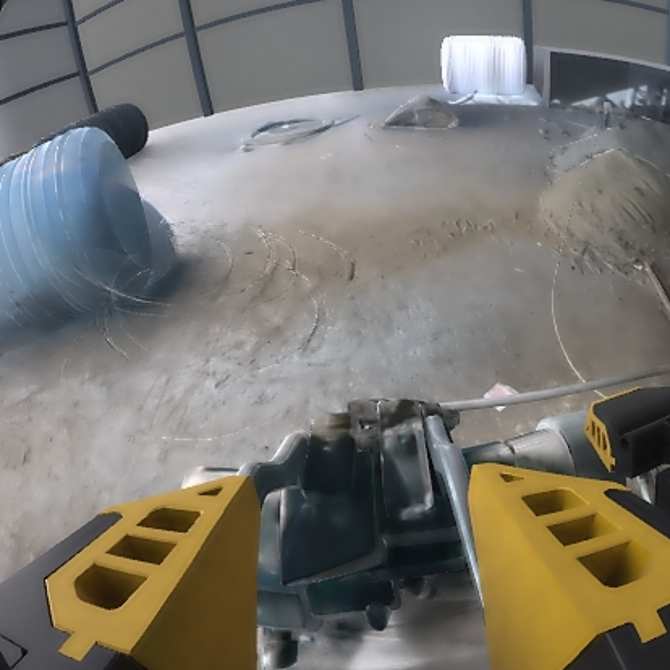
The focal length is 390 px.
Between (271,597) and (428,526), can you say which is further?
(271,597)

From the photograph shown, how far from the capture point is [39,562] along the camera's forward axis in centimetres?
4.3

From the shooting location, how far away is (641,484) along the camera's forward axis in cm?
92.4

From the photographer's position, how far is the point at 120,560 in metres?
0.049

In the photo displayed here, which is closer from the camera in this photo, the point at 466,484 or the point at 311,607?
the point at 466,484

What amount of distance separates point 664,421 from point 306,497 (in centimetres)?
16.7

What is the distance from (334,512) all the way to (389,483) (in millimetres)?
31

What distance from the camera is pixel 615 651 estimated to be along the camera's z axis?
2.4 centimetres

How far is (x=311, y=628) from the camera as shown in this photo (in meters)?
0.194

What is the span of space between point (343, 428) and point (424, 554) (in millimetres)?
90

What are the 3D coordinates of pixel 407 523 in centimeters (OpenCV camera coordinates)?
(3.4, 9.4, 17.8)

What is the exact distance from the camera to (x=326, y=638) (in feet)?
0.745

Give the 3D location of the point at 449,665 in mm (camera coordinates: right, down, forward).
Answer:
(70, 231, 195)

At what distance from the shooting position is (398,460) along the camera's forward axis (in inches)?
7.40

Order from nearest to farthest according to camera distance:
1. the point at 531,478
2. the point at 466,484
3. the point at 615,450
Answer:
the point at 531,478
the point at 466,484
the point at 615,450

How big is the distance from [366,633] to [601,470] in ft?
0.635

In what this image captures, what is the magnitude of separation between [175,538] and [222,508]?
1.3cm

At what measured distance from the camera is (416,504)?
0.172m

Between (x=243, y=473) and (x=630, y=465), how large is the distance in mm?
151

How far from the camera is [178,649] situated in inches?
1.59

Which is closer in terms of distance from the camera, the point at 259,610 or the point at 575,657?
the point at 575,657

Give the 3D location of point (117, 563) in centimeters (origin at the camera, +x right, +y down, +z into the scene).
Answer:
(-3.5, 3.6, 4.8)

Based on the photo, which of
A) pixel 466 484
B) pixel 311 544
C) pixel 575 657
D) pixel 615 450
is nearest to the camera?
pixel 575 657
